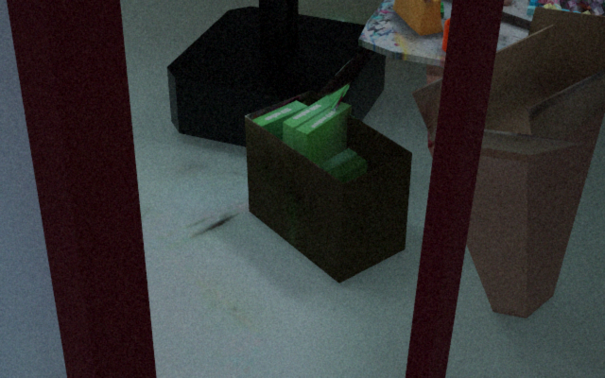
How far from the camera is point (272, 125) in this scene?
307.6cm

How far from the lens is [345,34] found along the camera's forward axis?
12.224ft

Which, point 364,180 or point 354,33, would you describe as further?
point 354,33

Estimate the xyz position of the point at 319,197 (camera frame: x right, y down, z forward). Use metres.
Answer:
(0.045, 0.024, 2.895)

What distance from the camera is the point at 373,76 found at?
3.66m

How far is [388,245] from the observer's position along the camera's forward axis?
3.03 meters

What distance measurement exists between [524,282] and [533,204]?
0.31m

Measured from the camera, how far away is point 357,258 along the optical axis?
296.1cm

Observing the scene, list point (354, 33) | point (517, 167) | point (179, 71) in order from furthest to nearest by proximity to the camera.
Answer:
point (354, 33)
point (179, 71)
point (517, 167)

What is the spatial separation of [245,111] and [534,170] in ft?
4.19

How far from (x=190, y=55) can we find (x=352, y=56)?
544mm

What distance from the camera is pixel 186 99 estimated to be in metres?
3.49

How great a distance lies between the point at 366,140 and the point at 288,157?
0.821ft

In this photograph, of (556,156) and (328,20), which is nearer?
(556,156)

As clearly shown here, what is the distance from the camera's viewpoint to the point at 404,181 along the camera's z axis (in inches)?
115.74

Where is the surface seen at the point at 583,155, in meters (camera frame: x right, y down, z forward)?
(0.676, -0.081, 2.566)

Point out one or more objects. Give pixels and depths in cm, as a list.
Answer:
- carton [350, 242]: 290.5 cm

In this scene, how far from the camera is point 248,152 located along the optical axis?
312.8cm
